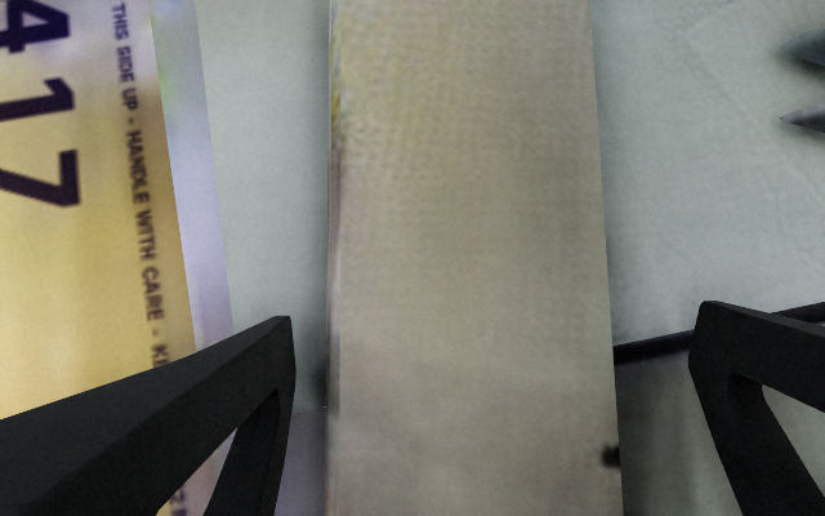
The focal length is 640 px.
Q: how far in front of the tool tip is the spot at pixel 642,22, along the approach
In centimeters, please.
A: The gripper's remaining advance to be level with the spot at pixel 642,22 is 5 centimetres.
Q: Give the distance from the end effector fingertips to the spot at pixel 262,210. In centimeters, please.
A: Measured at the fingertips, my distance to the spot at pixel 262,210 is 6 centimetres.
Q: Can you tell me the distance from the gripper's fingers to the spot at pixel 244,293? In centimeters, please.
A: From the fingertips, the distance to the spot at pixel 244,293 comes to 5 centimetres.
